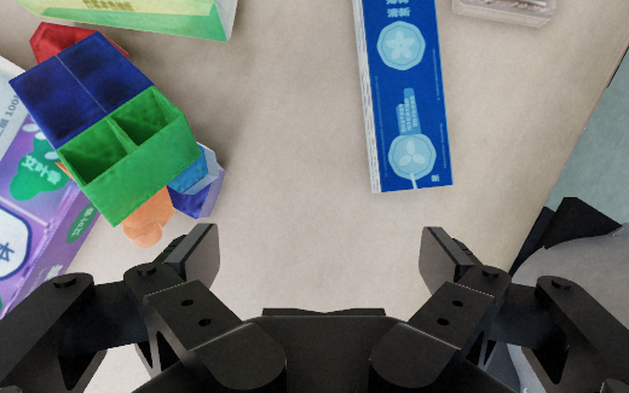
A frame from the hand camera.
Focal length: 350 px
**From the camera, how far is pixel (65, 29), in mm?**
261 millimetres

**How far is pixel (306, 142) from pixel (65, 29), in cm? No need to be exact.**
18 centimetres

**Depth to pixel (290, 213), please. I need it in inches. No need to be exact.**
12 inches

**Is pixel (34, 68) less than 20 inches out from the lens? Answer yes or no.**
yes

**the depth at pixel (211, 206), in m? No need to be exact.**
0.29 metres

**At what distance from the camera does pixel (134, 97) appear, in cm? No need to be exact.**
21 centimetres

